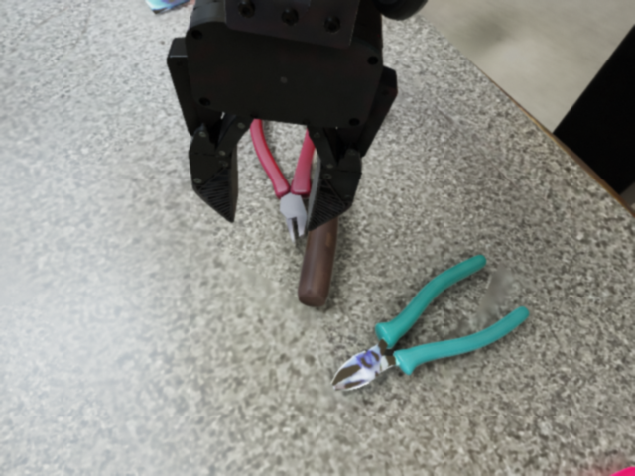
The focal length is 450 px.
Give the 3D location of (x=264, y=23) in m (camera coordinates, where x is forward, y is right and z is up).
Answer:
(0.141, -0.017, 0.068)

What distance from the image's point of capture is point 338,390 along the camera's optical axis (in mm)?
318

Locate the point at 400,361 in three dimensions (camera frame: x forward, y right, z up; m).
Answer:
(0.326, 0.060, -0.090)

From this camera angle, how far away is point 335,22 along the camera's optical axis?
13.8 cm

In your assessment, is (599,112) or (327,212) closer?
(327,212)

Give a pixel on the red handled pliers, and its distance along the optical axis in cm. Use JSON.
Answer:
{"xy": [295, 194], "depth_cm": 39.1}

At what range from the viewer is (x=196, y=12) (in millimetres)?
173

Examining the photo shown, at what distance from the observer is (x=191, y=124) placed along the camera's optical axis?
24.2cm

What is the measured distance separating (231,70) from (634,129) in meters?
0.657

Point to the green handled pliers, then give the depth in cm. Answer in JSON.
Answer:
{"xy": [411, 359], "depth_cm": 32.7}

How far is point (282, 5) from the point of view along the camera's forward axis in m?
0.137

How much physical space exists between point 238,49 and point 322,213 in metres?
0.143

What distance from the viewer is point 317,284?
0.336 m

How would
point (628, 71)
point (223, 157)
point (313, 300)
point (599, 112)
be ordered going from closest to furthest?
point (223, 157), point (313, 300), point (628, 71), point (599, 112)

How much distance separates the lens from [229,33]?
0.171 metres

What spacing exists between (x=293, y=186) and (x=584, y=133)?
1.794ft

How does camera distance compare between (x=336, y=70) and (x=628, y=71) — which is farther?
(x=628, y=71)

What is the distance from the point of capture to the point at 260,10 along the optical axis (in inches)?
5.42

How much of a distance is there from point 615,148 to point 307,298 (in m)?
0.580
